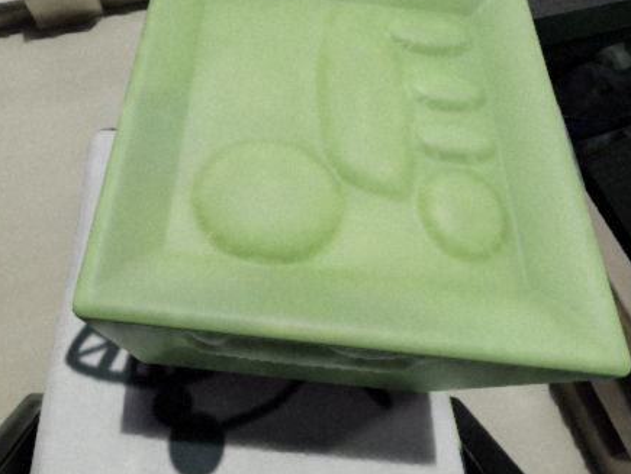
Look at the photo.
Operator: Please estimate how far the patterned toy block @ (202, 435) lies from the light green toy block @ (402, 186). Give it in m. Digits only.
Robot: 0.062
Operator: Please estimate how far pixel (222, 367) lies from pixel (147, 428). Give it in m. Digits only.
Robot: 0.016
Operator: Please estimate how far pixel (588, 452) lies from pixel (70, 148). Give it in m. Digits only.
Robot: 0.203
